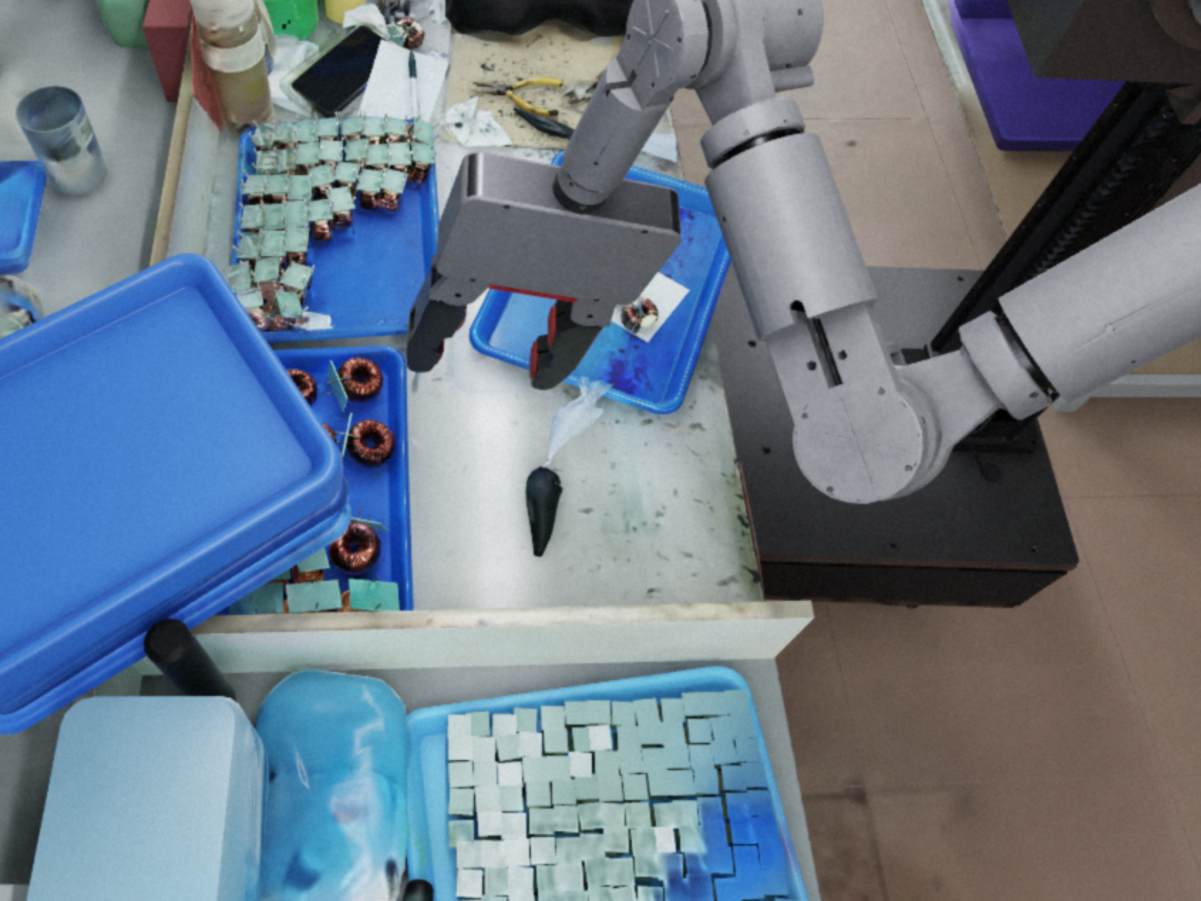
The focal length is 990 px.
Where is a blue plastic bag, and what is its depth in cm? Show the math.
Pixel: (350, 750)
Edges: (266, 817), (408, 817)
Size in the image = 408 − 266 = 142 px
Physical size ≈ 11.9 cm
Distance from the camera = focal length × physical size / size in the image = 990 × 11.9 / 142 = 83.0 cm
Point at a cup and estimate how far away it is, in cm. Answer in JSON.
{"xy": [69, 134], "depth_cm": 115.1}
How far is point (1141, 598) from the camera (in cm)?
177.6
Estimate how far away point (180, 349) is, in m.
0.826
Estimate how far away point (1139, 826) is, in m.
1.582
